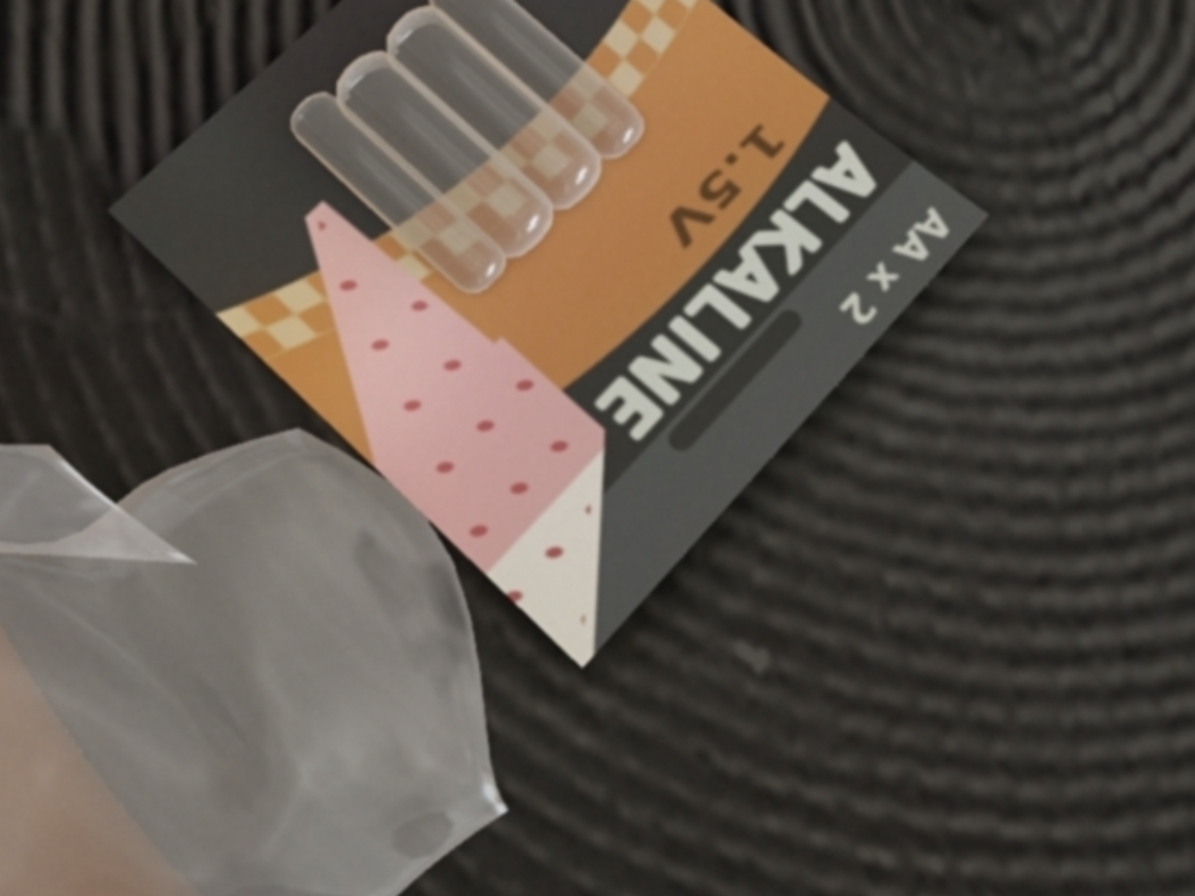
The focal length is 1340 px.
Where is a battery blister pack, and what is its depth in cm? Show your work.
Pixel: (679, 266)
Edge pixels: (331, 8), (785, 441)
Size in the image = sqrt((785 - 331)**2 + (441 - 8)**2) = 627 px
True size ~ 10.7 cm
Depth = focal length * true size / size in the image = 1340 * 10.7 / 627 = 22.9 cm
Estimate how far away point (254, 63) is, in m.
0.230
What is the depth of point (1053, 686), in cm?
21.0
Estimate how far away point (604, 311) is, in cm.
21.9
